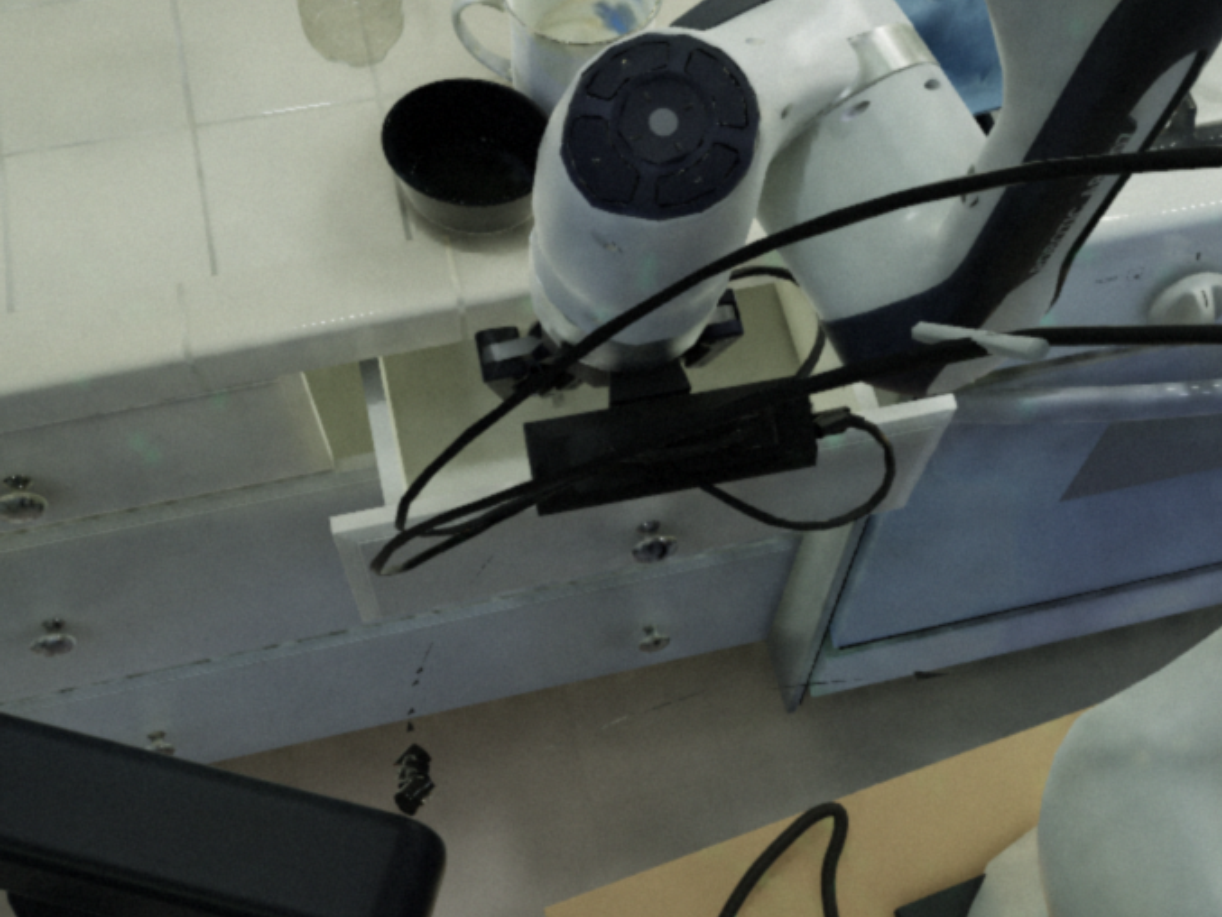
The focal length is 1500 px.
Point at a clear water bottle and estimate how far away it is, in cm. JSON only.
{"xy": [342, 11], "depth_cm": 87.8}
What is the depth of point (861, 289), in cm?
57.9
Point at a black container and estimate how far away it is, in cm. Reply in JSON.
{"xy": [452, 138], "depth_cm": 90.0}
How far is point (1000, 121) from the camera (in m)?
0.484
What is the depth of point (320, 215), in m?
0.876
